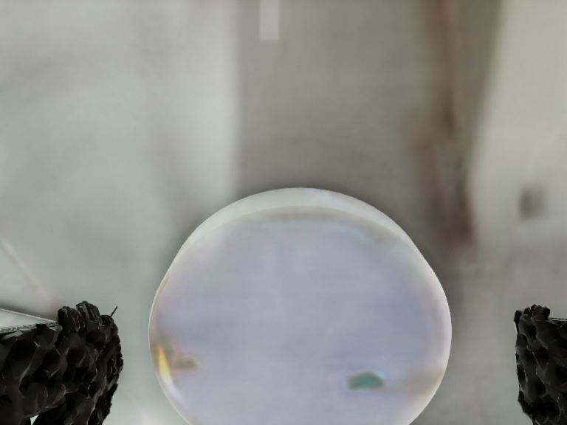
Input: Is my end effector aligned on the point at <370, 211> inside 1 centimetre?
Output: Nope
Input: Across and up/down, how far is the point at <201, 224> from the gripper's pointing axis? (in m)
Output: Left by 0.026 metres and up by 0.024 metres
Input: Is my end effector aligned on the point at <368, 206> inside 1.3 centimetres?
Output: Nope
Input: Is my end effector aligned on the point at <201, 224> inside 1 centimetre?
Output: Nope
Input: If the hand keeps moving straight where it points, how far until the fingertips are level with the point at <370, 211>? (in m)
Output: 0.007 metres
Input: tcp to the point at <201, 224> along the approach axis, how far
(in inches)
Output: 0.5 inches
